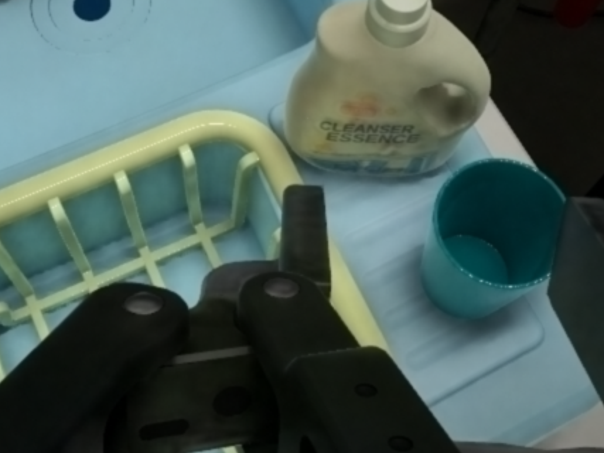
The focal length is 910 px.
How far back from the lens is the teal toy tumbler @ (490,251)? In centimeters, please. -> 31.9 cm.
Where along the depth axis is the spot at (391,392), counting from the camera? In centimeters, please. -> 9.5 cm.
What is the distance between the camera and the spot at (238,239)? In centimeters, please. -> 38.3 cm.
Depth check: is the spot at (9,425) in front of the spot at (466,99) from the camera's point of view? -> Yep.
What's the z-distance of the spot at (218,303) from the camera? In centimeters, please. -> 12.9 cm.
Estimate the true distance between the spot at (9,425) and the teal toy tumbler @ (490,251). In centimeters, please. -> 24.6 cm.
